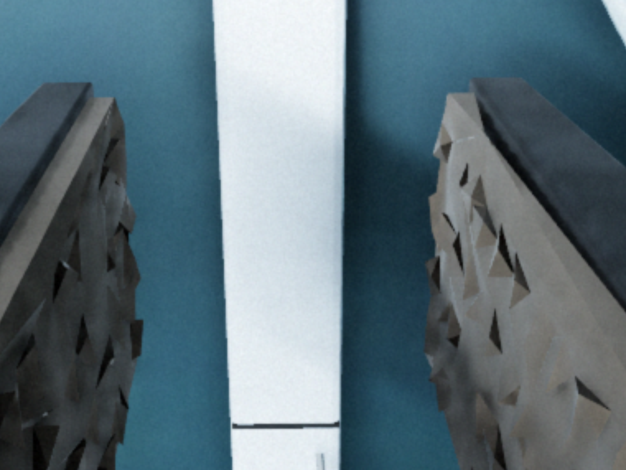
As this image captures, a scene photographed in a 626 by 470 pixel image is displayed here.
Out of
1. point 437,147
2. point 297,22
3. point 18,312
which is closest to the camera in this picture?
point 18,312

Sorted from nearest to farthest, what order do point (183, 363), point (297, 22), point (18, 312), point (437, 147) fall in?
point (18, 312) < point (437, 147) < point (297, 22) < point (183, 363)

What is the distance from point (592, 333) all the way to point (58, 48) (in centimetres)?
7.5

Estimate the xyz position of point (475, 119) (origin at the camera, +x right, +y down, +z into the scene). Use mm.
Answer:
(12, -8, 69)

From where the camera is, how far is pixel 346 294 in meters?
0.115

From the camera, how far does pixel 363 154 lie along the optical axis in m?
0.108

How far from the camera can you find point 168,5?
3.95 inches

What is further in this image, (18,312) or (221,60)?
(221,60)

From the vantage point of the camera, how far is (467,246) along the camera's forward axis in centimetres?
6.8

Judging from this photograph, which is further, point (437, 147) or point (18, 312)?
point (437, 147)

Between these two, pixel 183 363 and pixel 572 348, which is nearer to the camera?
pixel 572 348

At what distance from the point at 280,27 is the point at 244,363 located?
0.129 feet

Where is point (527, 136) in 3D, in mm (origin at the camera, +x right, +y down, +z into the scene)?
(14, -6, 63)

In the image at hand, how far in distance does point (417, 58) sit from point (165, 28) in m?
0.027

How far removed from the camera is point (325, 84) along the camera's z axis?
10.0 cm

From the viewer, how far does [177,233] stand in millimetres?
111

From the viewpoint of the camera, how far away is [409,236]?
112 millimetres

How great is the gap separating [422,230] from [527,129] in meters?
0.048

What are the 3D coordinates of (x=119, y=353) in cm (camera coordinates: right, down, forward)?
(-1.5, 0.9, 7.3)

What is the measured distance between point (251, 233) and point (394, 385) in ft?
0.098

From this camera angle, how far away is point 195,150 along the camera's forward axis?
107mm

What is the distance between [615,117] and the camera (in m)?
0.108
